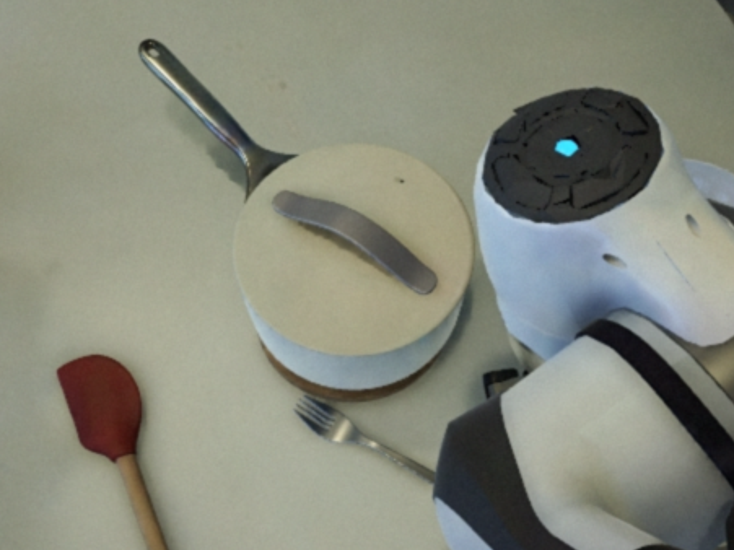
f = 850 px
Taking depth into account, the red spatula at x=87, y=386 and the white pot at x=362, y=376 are 256 millimeters apart.
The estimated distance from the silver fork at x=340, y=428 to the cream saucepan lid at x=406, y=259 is 177 millimeters.
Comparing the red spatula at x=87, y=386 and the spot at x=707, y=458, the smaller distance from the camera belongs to the spot at x=707, y=458.
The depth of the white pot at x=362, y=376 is 709 millimeters.
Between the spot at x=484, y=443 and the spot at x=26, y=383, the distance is 589 millimeters.
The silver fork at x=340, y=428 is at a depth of 762 millimeters.
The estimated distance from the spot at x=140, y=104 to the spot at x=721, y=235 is 740 millimeters.
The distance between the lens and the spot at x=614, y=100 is 329 millimeters.
